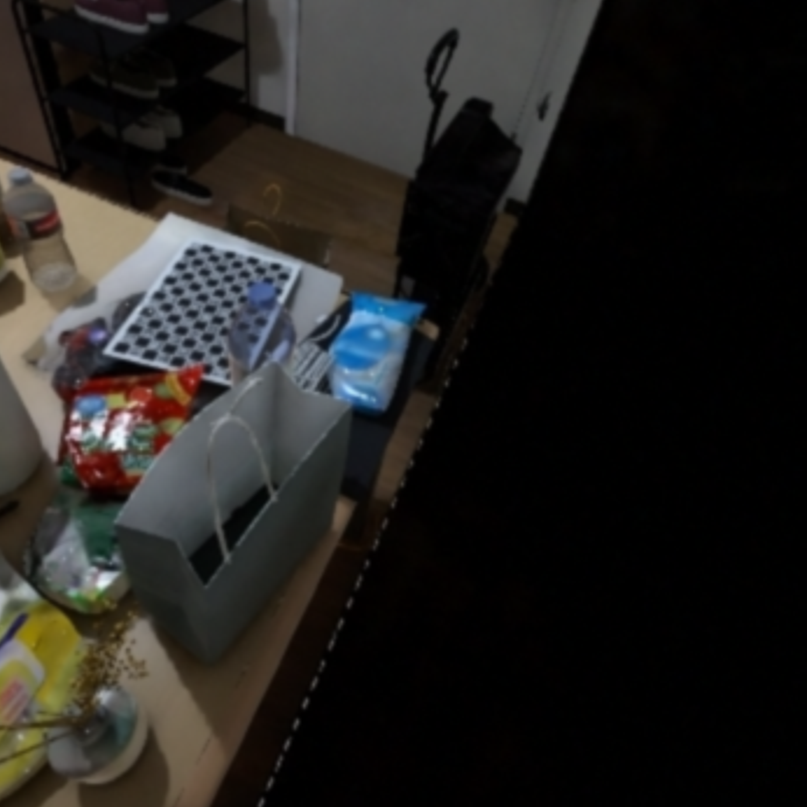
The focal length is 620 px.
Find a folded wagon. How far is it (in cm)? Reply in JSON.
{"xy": [430, 274], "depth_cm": 153.3}
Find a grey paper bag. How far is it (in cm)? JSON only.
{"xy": [197, 535], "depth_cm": 72.6}
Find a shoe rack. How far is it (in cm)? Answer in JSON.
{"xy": [92, 36], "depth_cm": 188.5}
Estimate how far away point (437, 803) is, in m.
1.256
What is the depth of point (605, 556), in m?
1.665
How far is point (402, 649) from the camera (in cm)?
143.5
